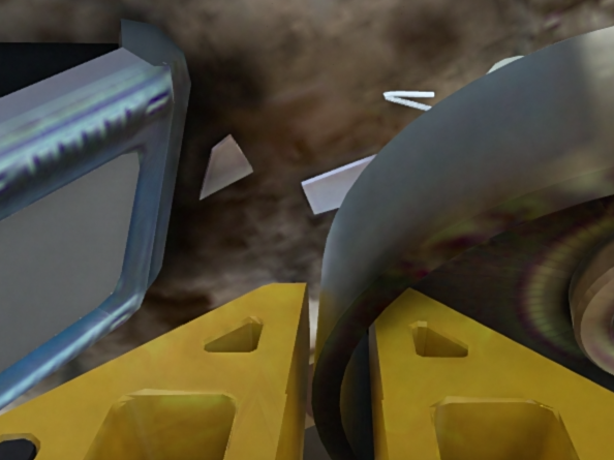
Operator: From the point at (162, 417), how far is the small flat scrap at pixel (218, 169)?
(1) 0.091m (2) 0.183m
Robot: (2) 0.183m
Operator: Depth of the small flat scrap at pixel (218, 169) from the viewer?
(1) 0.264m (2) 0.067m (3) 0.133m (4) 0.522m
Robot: (1) 0.264m
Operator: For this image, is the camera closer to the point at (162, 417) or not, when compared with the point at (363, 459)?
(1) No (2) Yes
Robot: (2) Yes
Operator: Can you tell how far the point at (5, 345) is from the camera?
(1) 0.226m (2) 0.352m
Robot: (1) 0.226m
